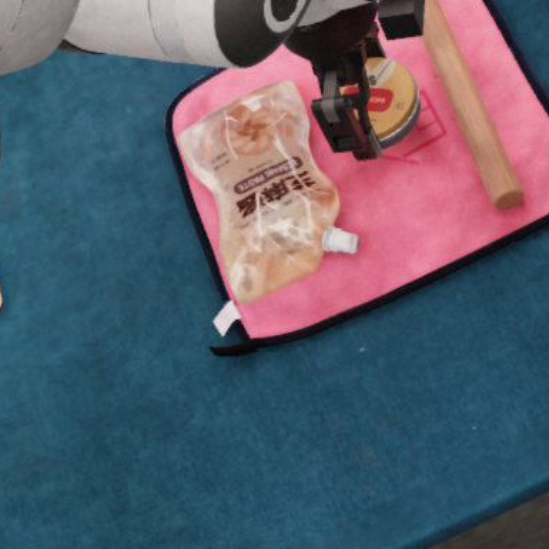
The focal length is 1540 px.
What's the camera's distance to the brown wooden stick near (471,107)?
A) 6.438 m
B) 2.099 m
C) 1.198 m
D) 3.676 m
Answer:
C)
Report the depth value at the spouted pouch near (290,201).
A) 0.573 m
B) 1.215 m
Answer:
B)
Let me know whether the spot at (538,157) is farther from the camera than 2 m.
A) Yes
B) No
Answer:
B)
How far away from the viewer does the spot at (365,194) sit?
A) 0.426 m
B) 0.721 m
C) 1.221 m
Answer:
C)
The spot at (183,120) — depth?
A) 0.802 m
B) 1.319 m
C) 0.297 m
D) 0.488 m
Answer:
B)
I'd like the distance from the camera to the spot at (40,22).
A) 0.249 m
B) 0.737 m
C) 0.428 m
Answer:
B)
